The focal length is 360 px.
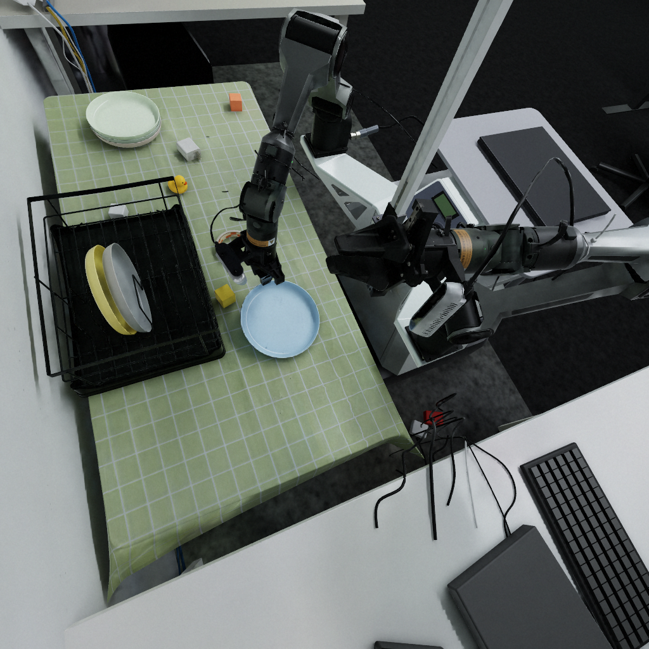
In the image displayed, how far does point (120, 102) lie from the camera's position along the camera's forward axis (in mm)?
1020

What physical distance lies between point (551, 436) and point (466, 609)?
0.38 m

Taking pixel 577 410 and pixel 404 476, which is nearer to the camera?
pixel 404 476

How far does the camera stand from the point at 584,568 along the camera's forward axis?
63.4 cm

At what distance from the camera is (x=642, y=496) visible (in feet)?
2.39

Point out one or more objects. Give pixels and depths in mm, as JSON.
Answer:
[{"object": "pale green disc", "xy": [121, 121], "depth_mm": 992}, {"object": "light blue plate", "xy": [283, 310], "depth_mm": 842}, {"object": "black dish rack", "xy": [55, 319], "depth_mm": 693}, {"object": "keyboard", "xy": [621, 584], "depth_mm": 638}]

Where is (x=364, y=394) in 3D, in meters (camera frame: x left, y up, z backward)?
(-0.090, -0.160, -0.812)

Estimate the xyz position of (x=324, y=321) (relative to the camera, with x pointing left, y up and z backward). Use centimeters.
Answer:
(0.1, 0.7, -87.1)

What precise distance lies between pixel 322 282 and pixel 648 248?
2.043ft

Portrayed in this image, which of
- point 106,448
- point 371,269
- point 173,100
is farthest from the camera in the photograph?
point 173,100

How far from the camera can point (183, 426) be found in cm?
72.1

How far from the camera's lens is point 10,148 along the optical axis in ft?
2.73

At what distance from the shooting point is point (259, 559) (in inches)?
22.64

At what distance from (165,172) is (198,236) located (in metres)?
0.23

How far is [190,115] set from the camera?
3.544ft

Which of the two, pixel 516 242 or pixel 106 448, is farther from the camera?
pixel 106 448

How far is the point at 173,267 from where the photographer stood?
33.44 inches

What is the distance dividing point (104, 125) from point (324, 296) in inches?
30.45
